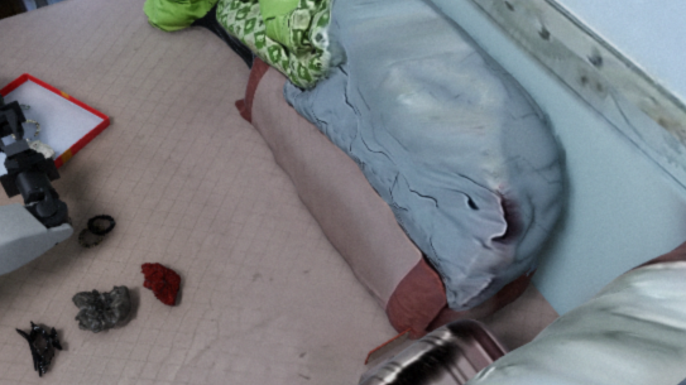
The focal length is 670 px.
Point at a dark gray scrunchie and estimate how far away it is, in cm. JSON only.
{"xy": [110, 306], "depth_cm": 131.4}
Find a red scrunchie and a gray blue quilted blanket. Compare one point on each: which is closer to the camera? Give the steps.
Red scrunchie: pixel (163, 280), depth: about 137.2 cm
Gray blue quilted blanket: pixel (385, 88), depth: about 120.4 cm
Comparison: 120.4 < 137.2
Closer: gray blue quilted blanket
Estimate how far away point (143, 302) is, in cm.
138.3
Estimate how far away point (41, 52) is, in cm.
177.8
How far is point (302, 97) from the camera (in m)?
1.489
